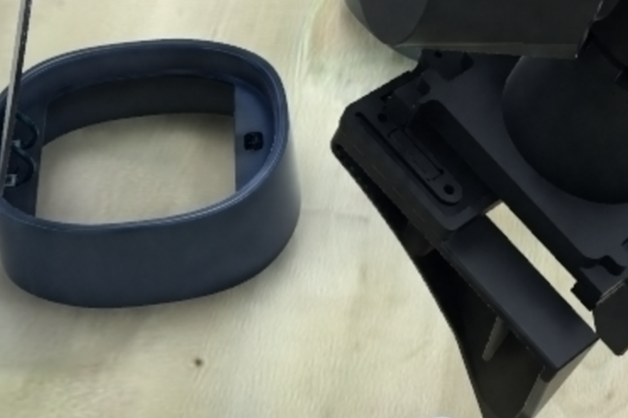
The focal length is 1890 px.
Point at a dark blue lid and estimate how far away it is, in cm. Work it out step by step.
Location: (268, 192)
Endpoints: (2, 91), (297, 163)
Size in the image = sqrt((297 - 2)**2 + (163 - 91)**2) = 304 px
True size ~ 12.5 cm
Depth = focal length * true size / size in the image = 1890 * 12.5 / 304 = 77.7 cm
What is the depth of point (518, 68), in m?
0.56
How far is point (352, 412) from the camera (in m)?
0.75
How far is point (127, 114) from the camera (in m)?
0.89
